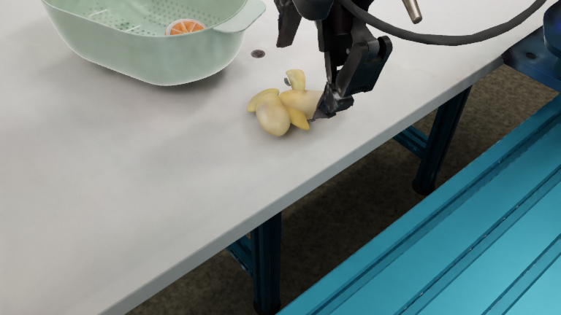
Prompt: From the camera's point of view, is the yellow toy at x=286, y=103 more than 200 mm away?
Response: Yep.

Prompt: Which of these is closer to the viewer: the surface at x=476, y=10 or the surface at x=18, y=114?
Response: Pretty sure it's the surface at x=18, y=114.

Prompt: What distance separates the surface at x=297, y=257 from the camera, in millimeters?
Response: Estimated at 1279 mm.

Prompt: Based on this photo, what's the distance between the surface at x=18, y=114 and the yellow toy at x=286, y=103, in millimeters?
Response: Around 308 mm.

